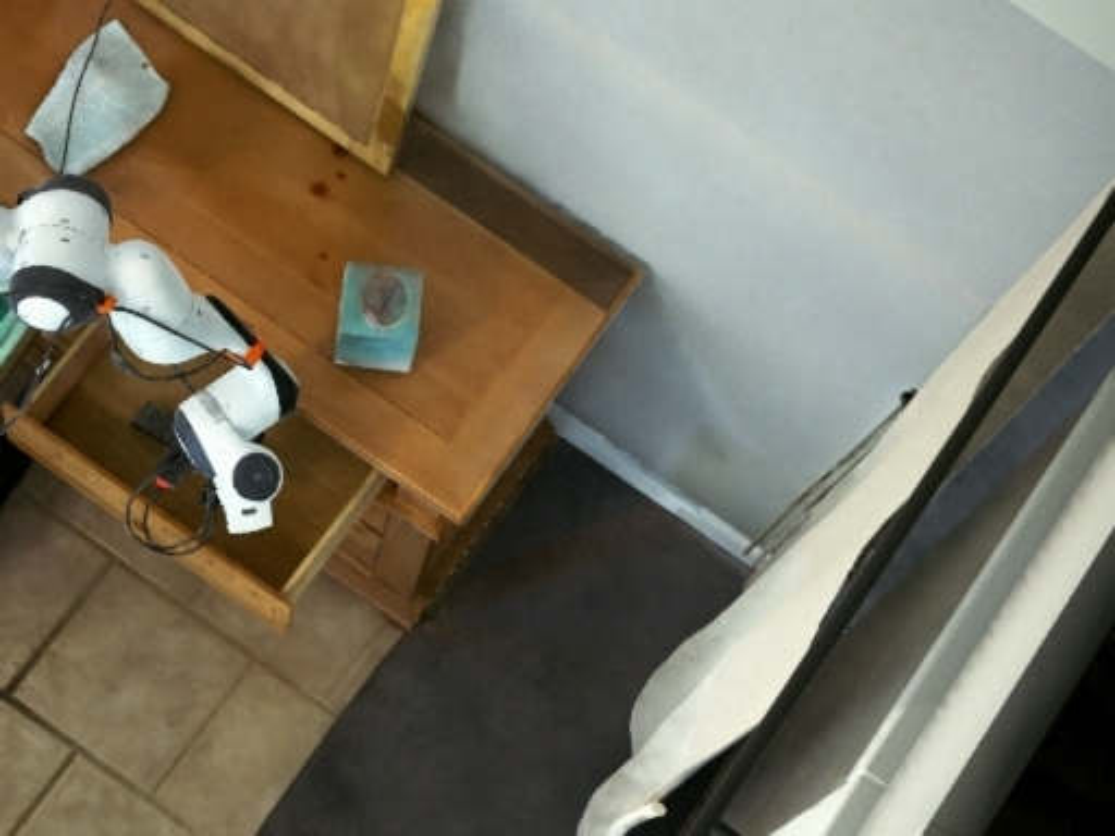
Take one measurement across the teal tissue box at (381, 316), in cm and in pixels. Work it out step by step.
Real size ≈ 11.6 cm
Edge pixels: (340, 312), (420, 321)
Size in the image = √((420 − 340)² + (321 − 312)²) = 81 px
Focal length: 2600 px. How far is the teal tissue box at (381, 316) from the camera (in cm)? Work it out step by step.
Depth = focal length × real size / size in the image = 2600 × 11.6 / 81 = 372.3 cm
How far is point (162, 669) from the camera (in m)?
4.567
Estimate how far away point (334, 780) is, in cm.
454.1
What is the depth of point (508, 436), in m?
3.866
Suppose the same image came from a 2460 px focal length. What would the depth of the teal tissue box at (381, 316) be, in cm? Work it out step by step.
Depth = focal length × real size / size in the image = 2460 × 11.6 / 81 = 352.3 cm
